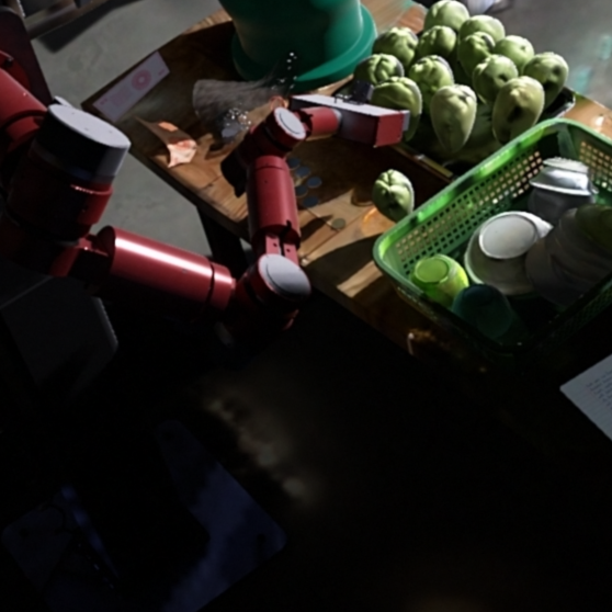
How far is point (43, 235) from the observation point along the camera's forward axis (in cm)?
154.4

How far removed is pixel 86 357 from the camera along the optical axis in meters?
2.18

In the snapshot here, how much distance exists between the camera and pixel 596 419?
1762mm

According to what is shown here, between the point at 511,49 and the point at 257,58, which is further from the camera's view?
the point at 257,58

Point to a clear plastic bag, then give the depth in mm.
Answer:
(247, 103), 2293 mm

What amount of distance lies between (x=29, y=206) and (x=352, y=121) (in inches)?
23.22

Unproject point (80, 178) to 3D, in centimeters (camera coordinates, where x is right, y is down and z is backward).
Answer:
(-24.5, -13.9, -151.2)

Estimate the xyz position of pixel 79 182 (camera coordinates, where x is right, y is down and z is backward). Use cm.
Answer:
(-24.7, -13.5, -151.4)

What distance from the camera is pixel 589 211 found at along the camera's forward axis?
1.94m

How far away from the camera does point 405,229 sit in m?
1.96

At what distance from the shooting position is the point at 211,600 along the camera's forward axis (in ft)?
8.25

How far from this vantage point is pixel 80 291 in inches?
82.76

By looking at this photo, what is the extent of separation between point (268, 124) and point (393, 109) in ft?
1.06

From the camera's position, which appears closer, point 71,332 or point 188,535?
point 71,332

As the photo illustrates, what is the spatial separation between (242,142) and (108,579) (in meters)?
1.04

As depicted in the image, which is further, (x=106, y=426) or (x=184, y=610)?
(x=184, y=610)

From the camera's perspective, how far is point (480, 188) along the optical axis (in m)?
2.01

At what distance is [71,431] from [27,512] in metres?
0.54

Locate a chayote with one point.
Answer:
(521,109)
